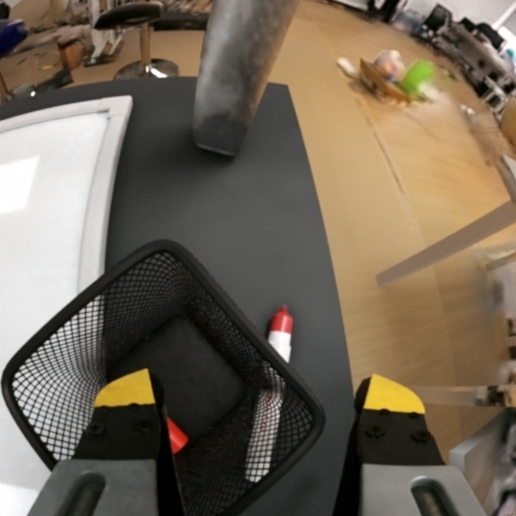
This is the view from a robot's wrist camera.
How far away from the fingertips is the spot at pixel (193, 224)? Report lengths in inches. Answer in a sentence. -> Measured from the fingertips, the spot at pixel (193, 224) is 4.9 in away.
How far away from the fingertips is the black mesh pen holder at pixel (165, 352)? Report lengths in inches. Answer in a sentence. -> Measured from the fingertips, the black mesh pen holder is 2.9 in away.
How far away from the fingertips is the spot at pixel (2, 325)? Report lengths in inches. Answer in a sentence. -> Measured from the fingertips, the spot at pixel (2, 325) is 7.3 in away.
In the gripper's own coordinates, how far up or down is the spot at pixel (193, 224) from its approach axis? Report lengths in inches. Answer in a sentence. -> For the arm to point straight at the spot at pixel (193, 224), its up/down shift in the end effector's frame is 3.2 in up.
